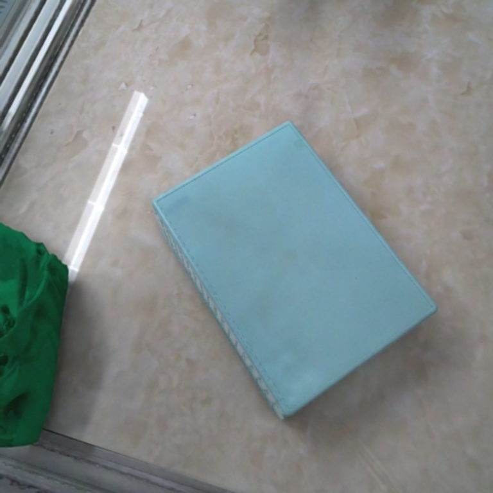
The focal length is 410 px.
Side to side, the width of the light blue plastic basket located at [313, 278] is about 7.9 inches.
